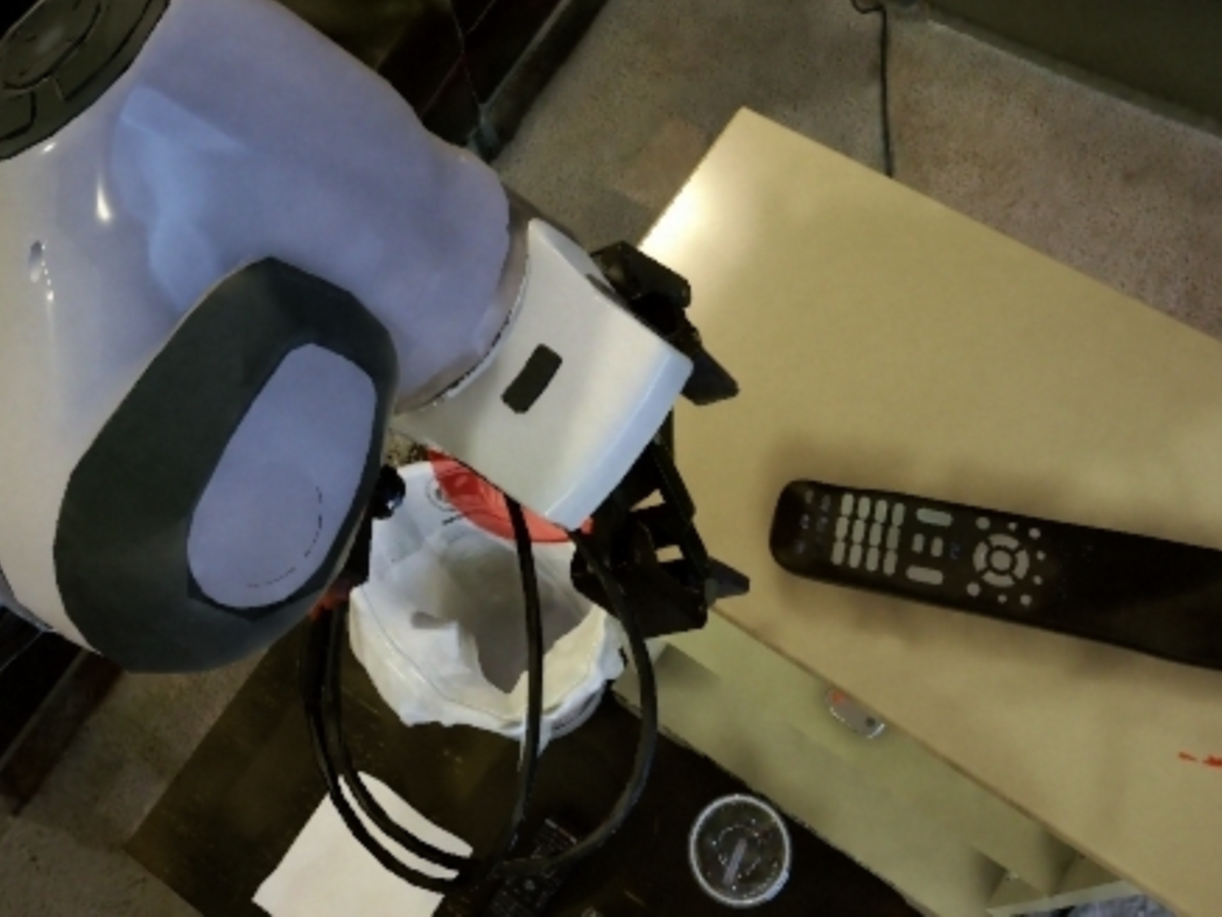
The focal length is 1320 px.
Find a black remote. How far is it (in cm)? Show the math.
Pixel: (1147, 591)
Edges: (1014, 623), (1034, 517)
Apparent size = sqrt((1034 - 1014)**2 + (623 - 517)**2) = 108 px
Actual size ~ 5.2 cm
Depth = focal length * actual size / apparent size = 1320 * 5.2 / 108 = 63.6 cm
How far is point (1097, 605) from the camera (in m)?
0.614
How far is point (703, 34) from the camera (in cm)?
215.2
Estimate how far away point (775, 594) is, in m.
0.663
